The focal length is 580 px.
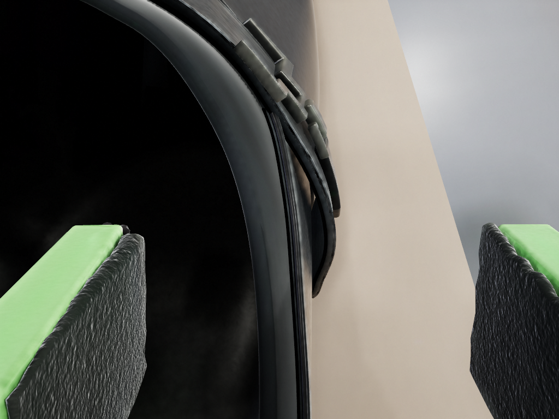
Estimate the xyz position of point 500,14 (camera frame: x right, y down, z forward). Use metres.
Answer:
(0.498, -0.439, 1.302)

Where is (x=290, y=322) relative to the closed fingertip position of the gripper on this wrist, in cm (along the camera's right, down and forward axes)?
(-0.3, 0.6, 0.6)

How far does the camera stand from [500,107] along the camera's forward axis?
48.52 inches

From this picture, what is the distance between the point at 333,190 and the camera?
0.344ft

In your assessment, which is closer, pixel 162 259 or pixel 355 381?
pixel 162 259

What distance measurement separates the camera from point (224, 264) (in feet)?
0.435

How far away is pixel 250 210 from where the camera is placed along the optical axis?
0.261 ft

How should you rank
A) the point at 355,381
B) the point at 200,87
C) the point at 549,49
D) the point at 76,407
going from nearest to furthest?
the point at 76,407 → the point at 200,87 → the point at 355,381 → the point at 549,49

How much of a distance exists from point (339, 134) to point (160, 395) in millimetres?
98

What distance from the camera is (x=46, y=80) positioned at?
0.494ft

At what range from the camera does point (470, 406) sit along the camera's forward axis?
162 millimetres

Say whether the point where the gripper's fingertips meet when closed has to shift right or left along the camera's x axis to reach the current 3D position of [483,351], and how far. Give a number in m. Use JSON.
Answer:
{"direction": "right", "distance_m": 0.022}

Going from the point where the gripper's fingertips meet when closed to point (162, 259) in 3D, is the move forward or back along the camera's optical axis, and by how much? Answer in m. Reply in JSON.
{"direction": "forward", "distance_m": 0.052}

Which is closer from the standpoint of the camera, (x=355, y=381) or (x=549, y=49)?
(x=355, y=381)

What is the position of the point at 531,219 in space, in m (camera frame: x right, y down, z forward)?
(0.508, 0.020, 1.166)

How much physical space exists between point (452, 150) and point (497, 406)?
3.855 ft

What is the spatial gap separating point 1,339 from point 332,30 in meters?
0.166

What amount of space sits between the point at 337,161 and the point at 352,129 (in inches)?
0.48

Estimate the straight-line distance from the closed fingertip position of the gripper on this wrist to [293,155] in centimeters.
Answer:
2.8

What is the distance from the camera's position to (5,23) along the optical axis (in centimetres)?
15.5

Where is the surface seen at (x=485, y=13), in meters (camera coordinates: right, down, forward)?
(0.461, -0.440, 1.297)

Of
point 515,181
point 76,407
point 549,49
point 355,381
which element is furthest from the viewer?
point 549,49

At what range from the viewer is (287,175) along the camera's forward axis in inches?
3.56

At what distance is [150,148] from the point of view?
5.89 inches

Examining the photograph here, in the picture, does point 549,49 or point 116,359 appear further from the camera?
point 549,49

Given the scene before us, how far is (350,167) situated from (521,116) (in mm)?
1178

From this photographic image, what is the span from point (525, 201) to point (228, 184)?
1.150 meters
